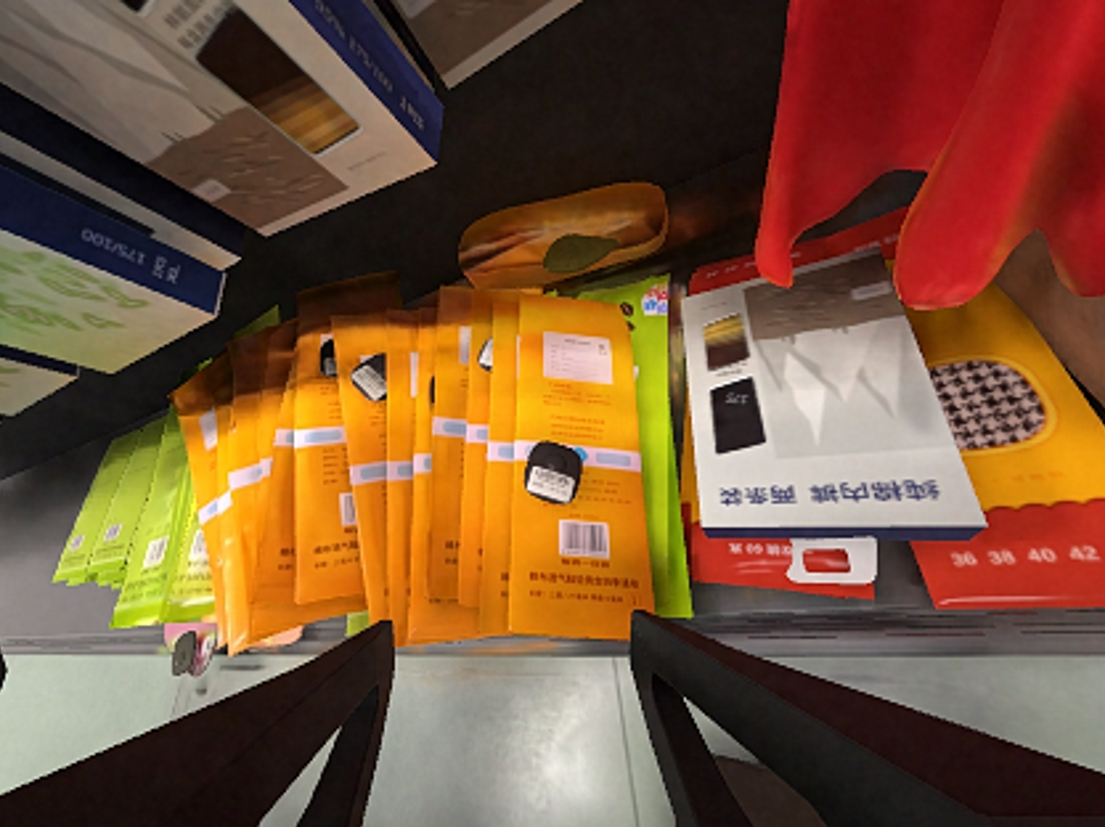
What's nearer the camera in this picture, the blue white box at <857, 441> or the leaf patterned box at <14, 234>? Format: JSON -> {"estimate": "leaf patterned box"}
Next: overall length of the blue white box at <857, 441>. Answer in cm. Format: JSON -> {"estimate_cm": 22.5}
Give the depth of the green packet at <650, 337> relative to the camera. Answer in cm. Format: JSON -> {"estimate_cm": 39.7}
